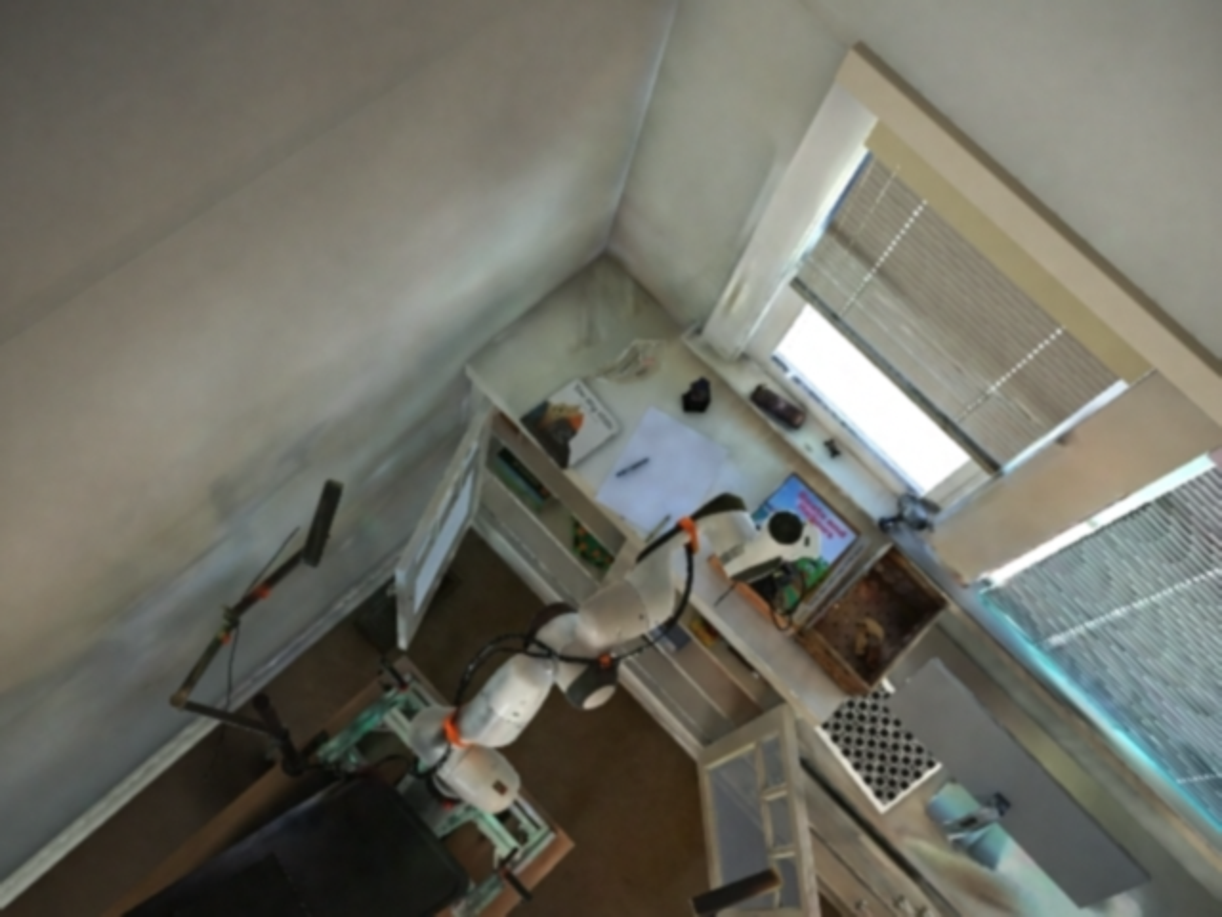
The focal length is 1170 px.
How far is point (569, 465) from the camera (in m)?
2.696
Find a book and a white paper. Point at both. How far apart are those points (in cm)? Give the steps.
Book: pixel (568, 426), depth ≈ 273.0 cm
White paper: pixel (694, 472), depth ≈ 275.4 cm
Offset in the image plane ≈ 31.4 cm
Depth offset = 275.4 − 273.0 = 2.4 cm
Distance = √(offset in the image plane² + depth offset²) = √(31.4² + 2.4²) = 31.5 cm
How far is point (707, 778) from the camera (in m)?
3.403
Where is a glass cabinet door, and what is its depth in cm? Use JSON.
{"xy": [436, 558], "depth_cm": 330.6}
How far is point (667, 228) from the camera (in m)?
2.650
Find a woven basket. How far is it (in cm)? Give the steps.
Location: (886, 574)
Edges: (826, 670), (921, 573)
Span in pixels = √((921 − 826)² + (670 − 573)²) = 136 px
Real span ≈ 30.6 cm
Distance from the camera = focal length × real span ÷ span in pixels = 1170 × 30.6 ÷ 136 = 263.2 cm
